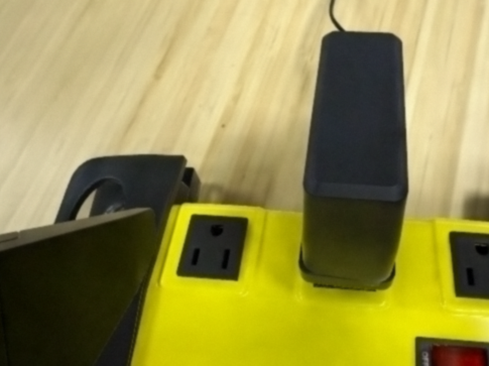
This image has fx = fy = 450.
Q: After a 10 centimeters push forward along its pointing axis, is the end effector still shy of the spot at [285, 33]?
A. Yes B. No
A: A
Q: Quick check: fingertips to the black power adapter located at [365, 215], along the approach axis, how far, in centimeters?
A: 1.6 centimeters.
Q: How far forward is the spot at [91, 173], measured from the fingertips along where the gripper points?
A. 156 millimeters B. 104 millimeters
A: B
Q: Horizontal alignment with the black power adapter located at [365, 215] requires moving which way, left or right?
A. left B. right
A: B
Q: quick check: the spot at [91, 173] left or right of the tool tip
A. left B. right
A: A
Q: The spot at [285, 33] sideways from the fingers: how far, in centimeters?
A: Left 2.0 centimeters.
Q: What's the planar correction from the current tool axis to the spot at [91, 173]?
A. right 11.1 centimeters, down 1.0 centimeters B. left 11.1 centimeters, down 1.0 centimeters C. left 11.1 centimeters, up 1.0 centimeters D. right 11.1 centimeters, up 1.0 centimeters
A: B
